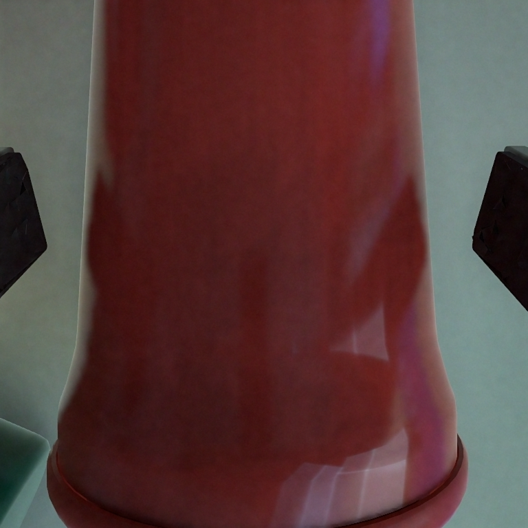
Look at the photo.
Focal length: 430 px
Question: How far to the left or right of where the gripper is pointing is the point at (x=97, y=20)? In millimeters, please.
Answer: Looks like 30 mm to the left.

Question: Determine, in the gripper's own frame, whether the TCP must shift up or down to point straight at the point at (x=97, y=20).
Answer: Move up.

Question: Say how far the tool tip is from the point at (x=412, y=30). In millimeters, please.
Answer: Around 45 mm to the point at (x=412, y=30).

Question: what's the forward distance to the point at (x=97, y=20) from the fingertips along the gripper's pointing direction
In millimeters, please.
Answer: Estimated 6 mm.

